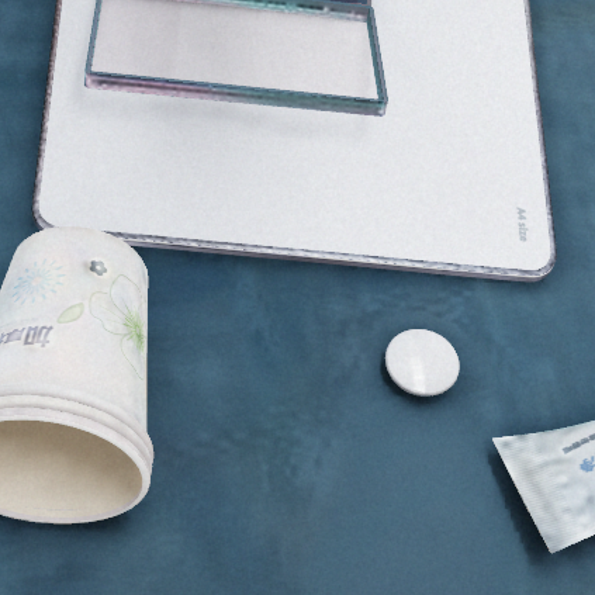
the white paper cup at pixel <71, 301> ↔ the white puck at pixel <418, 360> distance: 0.144 m
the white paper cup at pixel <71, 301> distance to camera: 0.469 m
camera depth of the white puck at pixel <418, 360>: 0.536 m
